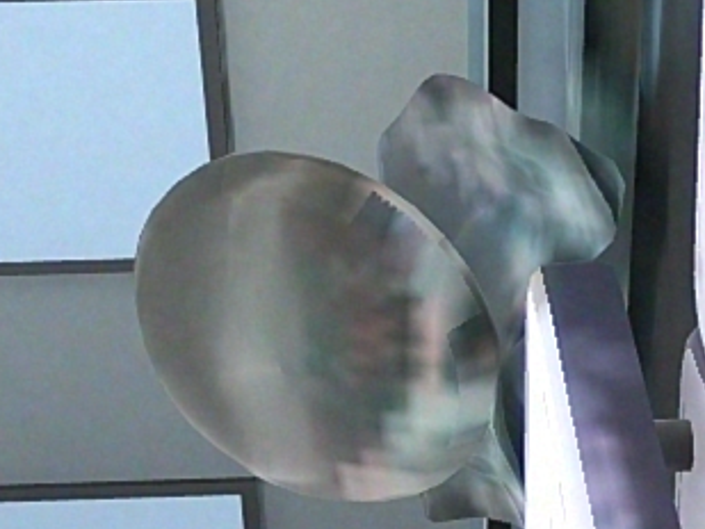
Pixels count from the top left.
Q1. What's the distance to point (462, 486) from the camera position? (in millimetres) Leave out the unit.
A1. 728

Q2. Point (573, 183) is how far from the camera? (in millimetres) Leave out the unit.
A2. 613

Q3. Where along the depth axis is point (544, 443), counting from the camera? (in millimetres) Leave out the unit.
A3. 199

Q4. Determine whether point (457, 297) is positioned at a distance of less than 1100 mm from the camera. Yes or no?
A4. Yes.

